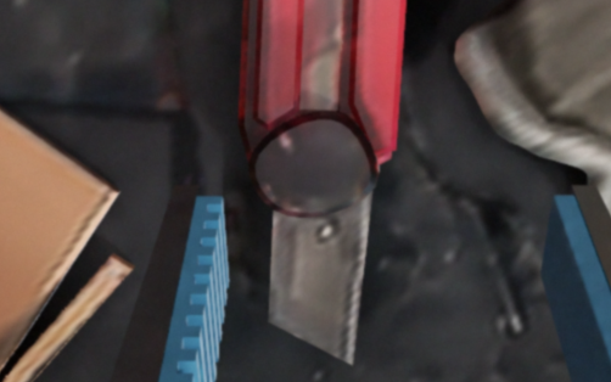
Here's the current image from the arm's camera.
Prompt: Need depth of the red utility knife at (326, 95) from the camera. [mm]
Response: Estimated at 205 millimetres.

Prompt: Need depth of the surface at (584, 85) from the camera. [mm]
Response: Estimated at 183 millimetres.

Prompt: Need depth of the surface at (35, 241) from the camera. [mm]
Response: Estimated at 225 millimetres.

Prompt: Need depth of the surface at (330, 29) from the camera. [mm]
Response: Estimated at 202 millimetres.

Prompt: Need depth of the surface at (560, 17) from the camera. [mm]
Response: Estimated at 180 millimetres.

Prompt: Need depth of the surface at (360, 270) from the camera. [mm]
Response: Estimated at 217 millimetres.

